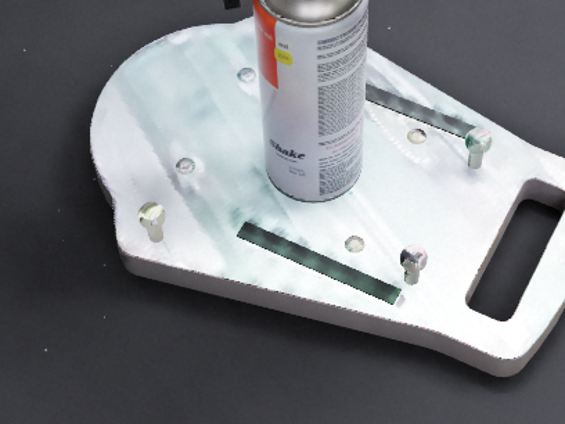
**What's the distance to the spot at pixel (121, 229) from the camera position (m)? A rough figure will do.**
0.67 metres.

**Which would the camera see as farther away: the spot at pixel (54, 112) or the spot at pixel (326, 92)?**
The spot at pixel (54, 112).

**How far is the mounting plate @ (205, 171) to the spot at pixel (121, 229) (m)? A rough figure will do.**
0.06 metres.

**is the mounting plate @ (205, 171) further away than 0.3 metres from cam**
Yes.

